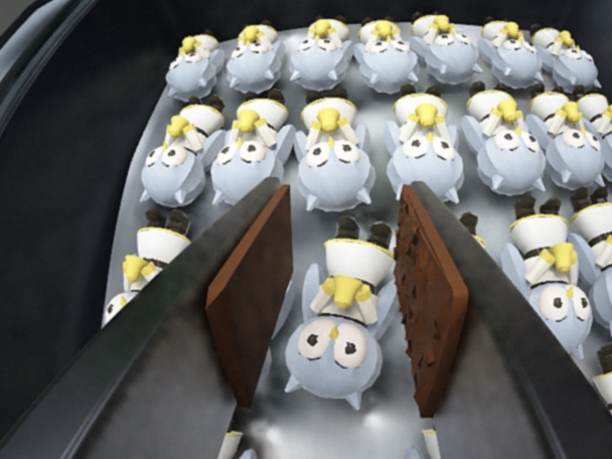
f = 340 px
The distance from the fingertips to the spot at (543, 193) is 10.4cm.
